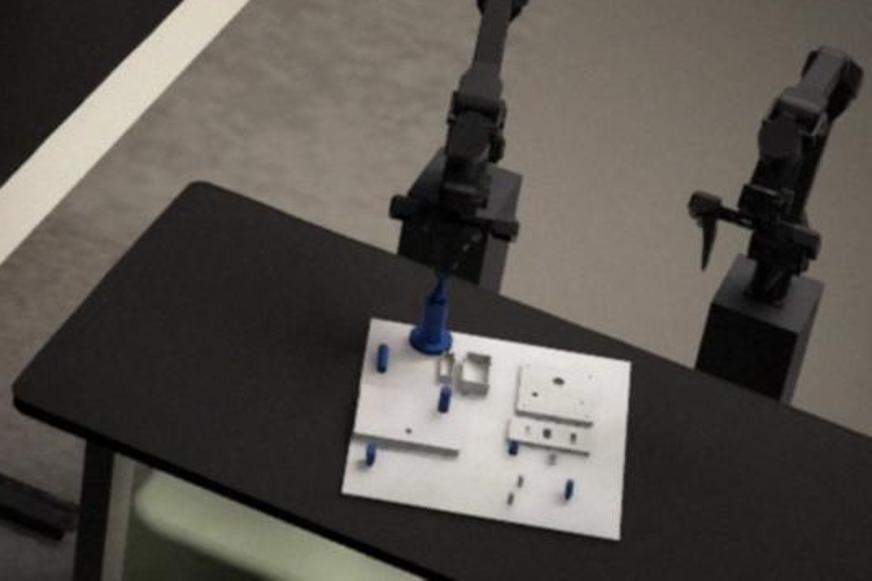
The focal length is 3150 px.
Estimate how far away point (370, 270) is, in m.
4.699
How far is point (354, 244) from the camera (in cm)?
474.4
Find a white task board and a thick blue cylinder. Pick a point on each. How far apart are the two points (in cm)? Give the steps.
White task board: pixel (453, 467), depth ≈ 436.9 cm
Thick blue cylinder: pixel (431, 329), depth ≈ 454.0 cm
Gap across the image ≈ 18.9 cm
Depth gap = 454.0 - 436.9 = 17.1 cm
Total distance = √(gap across the image² + depth gap²) = √(18.9² + 17.1²) = 25.5 cm
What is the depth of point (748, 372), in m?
4.791
